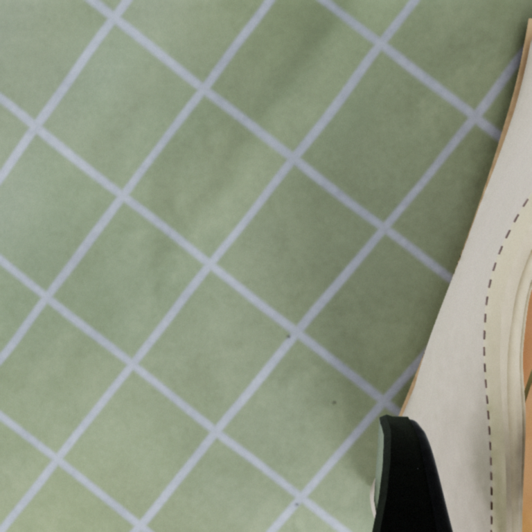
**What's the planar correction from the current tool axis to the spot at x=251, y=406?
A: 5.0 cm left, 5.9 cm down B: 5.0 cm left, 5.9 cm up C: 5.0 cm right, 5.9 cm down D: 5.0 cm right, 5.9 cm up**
A: 5.0 cm left, 5.9 cm down

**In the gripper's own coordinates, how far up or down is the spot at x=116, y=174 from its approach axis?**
1.8 cm up

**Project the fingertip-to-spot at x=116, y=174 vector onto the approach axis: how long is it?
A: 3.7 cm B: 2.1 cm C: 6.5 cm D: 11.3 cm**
D: 11.3 cm

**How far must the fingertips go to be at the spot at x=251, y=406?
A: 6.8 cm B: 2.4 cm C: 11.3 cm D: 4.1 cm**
C: 11.3 cm

